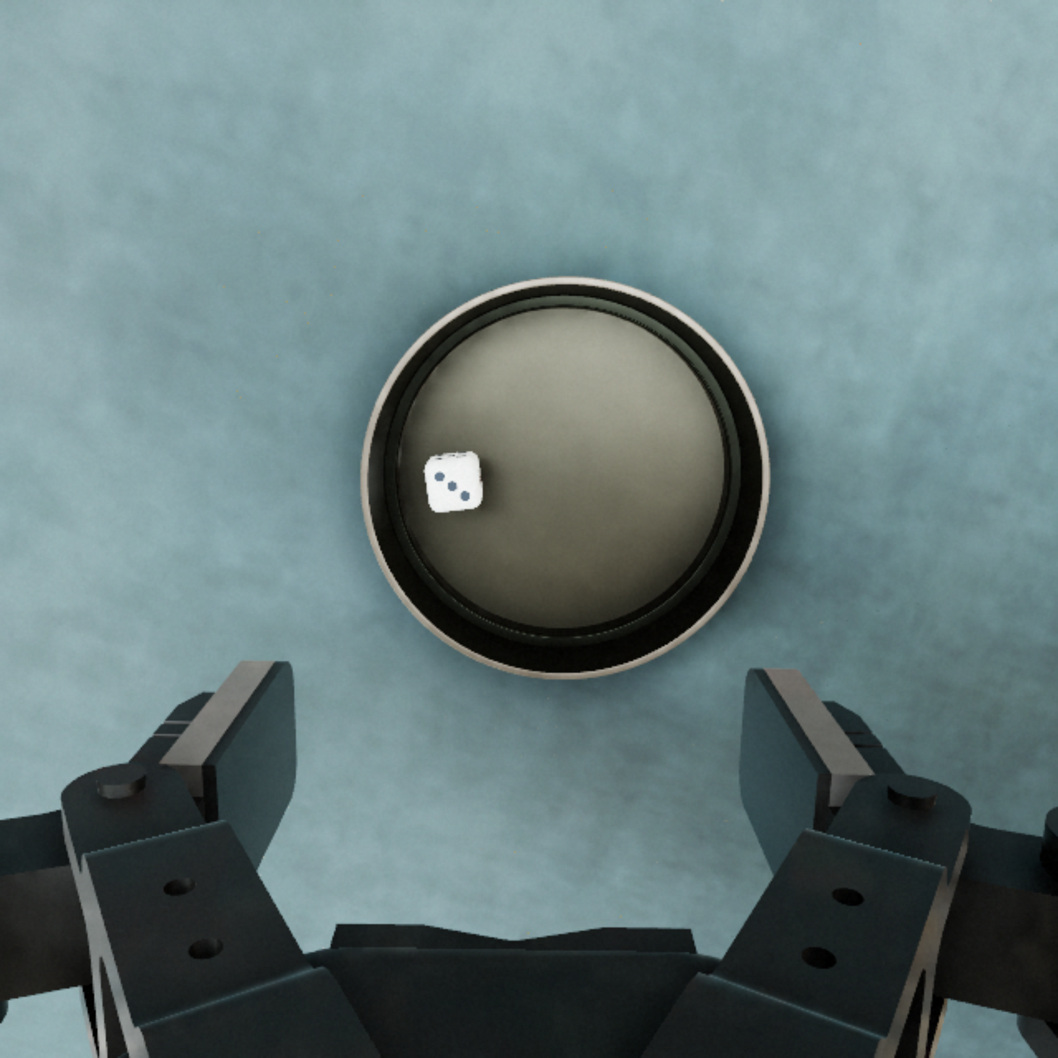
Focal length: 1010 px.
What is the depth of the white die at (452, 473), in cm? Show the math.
Actual size ≈ 1.2 cm
Edges: (450, 453), (457, 510)
Apparent size = √((457 − 450)² + (510 − 453)²) = 57 px
Distance from the camera = focal length × actual size ÷ apparent size = 1010 × 1.2 ÷ 57 = 21.3 cm
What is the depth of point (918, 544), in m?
0.23
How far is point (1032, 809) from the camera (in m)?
0.24
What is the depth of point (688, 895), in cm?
24.6
